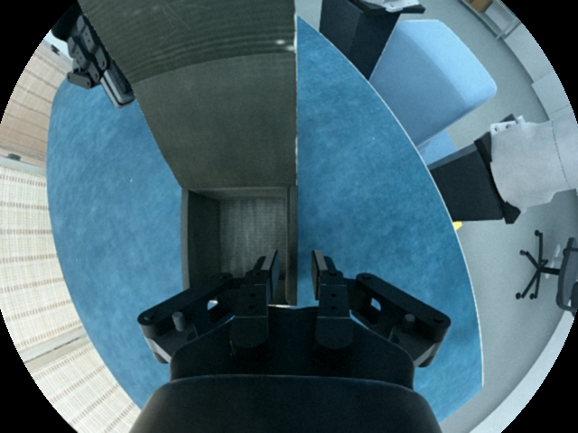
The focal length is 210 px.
finger-to-spot at pixel (362, 93) gap: 10.4 inches
the spot at pixel (423, 282) gripper-relative location: 7.2 inches to the right, 3.0 inches down, 3.4 inches forward
range to the spot at pixel (436, 306) from gripper tips: 10.1 inches
